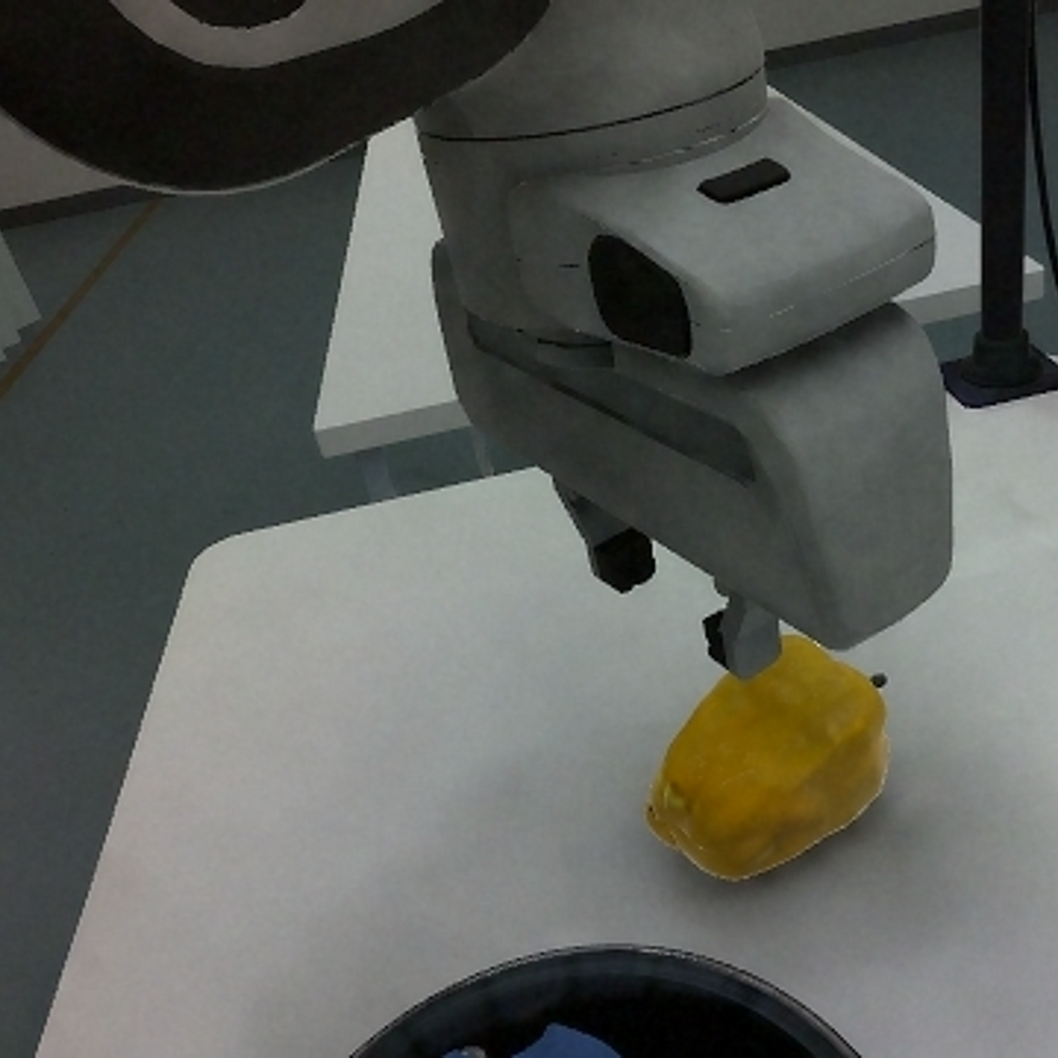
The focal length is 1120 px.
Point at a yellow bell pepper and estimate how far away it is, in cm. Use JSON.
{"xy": [756, 736], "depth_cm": 42.5}
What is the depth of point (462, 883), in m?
0.465
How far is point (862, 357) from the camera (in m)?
0.245
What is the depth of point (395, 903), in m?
0.462
